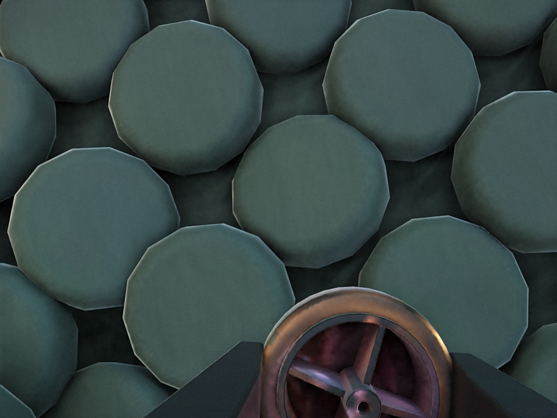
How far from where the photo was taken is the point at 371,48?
0.560 feet

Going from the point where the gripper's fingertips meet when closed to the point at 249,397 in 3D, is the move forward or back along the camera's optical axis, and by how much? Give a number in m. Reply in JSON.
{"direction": "back", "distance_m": 0.024}

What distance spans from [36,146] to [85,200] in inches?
0.86

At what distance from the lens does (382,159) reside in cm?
16.8

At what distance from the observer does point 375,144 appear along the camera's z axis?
0.169m

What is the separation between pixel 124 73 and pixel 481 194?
4.01 inches

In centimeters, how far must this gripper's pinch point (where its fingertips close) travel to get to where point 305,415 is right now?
0.9

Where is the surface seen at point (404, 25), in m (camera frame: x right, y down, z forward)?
(0.035, -0.051, 0.173)

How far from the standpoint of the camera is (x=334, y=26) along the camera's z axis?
0.183 m

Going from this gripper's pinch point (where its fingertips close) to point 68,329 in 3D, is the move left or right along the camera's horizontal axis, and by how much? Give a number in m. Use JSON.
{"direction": "left", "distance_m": 0.064}

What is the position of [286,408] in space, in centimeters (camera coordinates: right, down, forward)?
(0.1, 3.2, 10.0)

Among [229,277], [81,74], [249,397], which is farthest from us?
[81,74]

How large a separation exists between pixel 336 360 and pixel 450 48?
0.336 ft

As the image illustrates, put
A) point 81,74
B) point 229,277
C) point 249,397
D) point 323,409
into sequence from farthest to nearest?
point 81,74 → point 229,277 → point 323,409 → point 249,397

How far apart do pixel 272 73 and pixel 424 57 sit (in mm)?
46

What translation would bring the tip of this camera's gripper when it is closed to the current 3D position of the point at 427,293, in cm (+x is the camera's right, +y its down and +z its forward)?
(2.7, -0.8, 4.8)

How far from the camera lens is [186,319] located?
153 millimetres

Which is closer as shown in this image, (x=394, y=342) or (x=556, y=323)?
(x=394, y=342)

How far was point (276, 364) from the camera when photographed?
100mm

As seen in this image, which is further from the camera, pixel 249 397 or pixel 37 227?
pixel 37 227

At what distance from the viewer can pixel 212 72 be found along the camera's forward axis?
0.171 metres

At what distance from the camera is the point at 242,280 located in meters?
0.152

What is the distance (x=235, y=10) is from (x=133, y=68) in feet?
0.107

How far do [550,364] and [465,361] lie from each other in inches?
2.47

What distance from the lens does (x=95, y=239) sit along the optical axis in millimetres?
159

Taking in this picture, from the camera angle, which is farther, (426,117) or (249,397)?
(426,117)

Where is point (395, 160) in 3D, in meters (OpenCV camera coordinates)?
(0.035, -0.014, 0.184)
